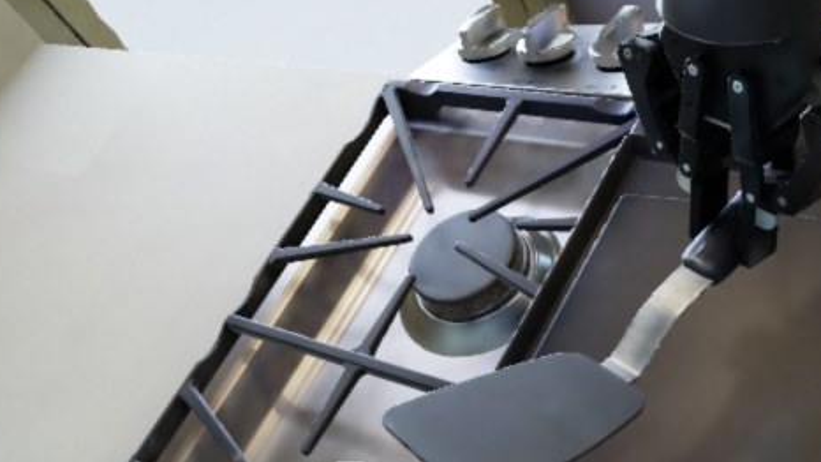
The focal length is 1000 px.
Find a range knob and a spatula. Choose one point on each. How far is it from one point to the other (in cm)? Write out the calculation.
Range knob: pixel (548, 25), depth ~ 82.6 cm
Spatula: pixel (568, 417), depth ~ 46.6 cm
Gap in the image plane ~ 29.6 cm
Depth gap = 82.6 - 46.6 = 36.0 cm
Total distance = sqrt(gap in the image plane**2 + depth gap**2) = sqrt(29.6**2 + 36.0**2) = 46.6 cm
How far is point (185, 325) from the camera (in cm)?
86.3
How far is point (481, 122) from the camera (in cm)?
83.9
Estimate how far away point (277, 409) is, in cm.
79.6
